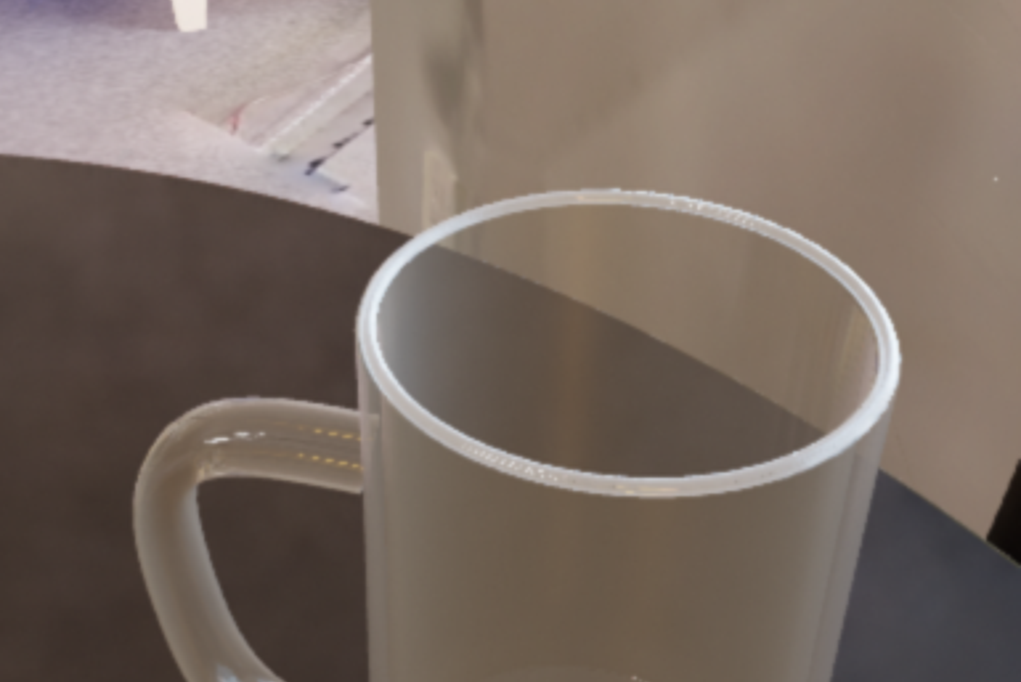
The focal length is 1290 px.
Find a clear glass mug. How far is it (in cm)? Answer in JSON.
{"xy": [526, 412], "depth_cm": 27.1}
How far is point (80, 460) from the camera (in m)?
0.424
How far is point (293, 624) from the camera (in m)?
0.361
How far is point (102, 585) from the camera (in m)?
0.376
